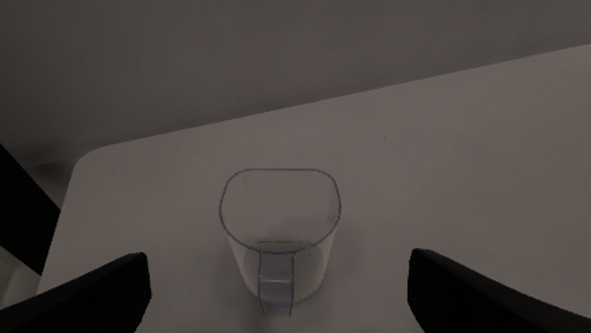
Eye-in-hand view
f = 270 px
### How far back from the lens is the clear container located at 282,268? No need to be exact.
Roughly 13 centimeters.

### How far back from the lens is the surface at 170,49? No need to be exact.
Roughly 29 centimeters.

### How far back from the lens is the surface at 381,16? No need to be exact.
Roughly 37 centimeters.

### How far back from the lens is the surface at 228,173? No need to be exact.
Roughly 29 centimeters.

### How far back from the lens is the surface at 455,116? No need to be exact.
Roughly 37 centimeters.

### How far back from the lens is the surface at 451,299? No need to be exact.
Roughly 8 centimeters.

